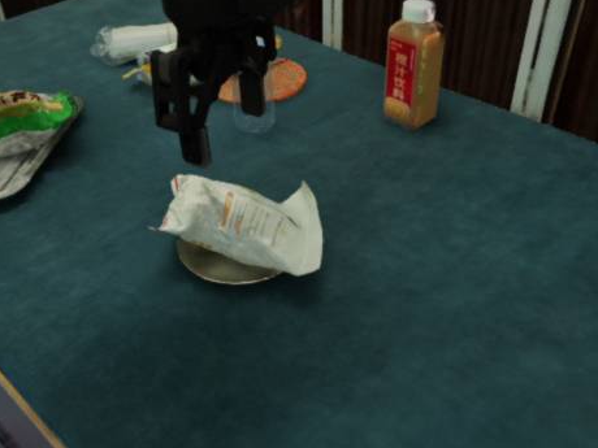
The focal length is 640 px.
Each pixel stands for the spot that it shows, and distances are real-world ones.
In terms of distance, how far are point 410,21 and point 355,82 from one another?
0.648 ft

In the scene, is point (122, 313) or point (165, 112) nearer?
point (165, 112)

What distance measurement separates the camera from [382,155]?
81.7cm

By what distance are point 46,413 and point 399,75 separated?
57.0cm

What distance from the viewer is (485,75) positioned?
0.961 metres

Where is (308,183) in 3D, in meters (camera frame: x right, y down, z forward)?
(0.012, -0.049, 0.773)

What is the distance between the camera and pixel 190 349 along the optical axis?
579 millimetres

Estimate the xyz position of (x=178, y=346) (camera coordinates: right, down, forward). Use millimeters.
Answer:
(-109, 111, 583)

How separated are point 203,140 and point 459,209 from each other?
0.340 meters

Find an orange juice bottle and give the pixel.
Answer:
[419, 52]

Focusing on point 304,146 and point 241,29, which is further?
point 304,146

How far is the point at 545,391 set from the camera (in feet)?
1.745

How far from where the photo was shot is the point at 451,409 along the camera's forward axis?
1.710 ft

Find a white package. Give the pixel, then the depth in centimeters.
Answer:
(216, 207), 63.0 centimeters

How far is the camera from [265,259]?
24.36 inches

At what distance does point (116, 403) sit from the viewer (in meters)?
0.537

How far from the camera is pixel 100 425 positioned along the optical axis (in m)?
0.521

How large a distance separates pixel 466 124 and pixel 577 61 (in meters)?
0.165

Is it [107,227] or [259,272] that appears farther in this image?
[107,227]
